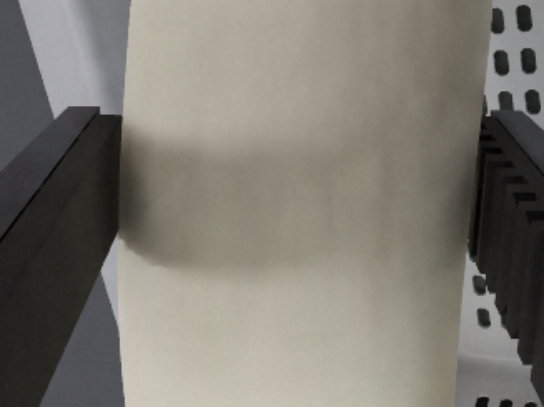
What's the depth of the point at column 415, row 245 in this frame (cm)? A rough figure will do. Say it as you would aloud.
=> Eight centimetres.
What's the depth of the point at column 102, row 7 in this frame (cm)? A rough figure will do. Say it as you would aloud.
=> Fifteen centimetres.
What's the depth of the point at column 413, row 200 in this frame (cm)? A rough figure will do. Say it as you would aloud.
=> Eight centimetres.
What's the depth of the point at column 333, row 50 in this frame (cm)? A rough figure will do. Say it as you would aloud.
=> Seven centimetres.
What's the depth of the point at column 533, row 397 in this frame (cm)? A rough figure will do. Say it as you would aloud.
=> Twenty-five centimetres.
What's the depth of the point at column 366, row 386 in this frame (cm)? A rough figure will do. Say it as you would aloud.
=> Eight centimetres.
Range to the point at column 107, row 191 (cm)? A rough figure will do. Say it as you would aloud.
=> Nine centimetres.
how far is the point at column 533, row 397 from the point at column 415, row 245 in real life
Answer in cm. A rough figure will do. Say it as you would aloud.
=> Twenty centimetres.
